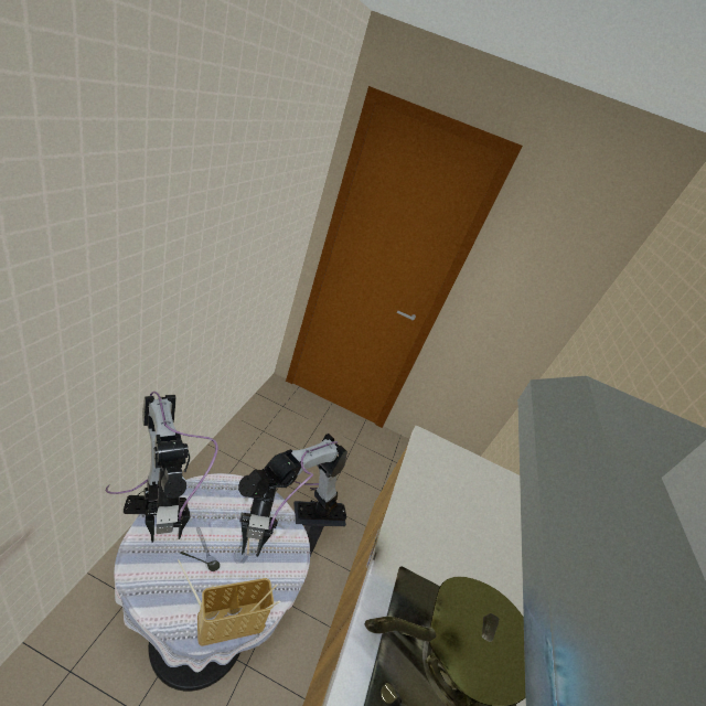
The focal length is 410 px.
Check which of the spot at pixel 330,439 and the spot at pixel 245,479 is farther from the camera. The spot at pixel 330,439.
How far does the wok located at 461,629 lie from the point of view of this shot? Roughly is fine. 118 centimeters.
Between the tan plastic utensil basket located at 249,627 and the wok located at 461,629, how far is it? Roughly is fine. 62 centimeters.
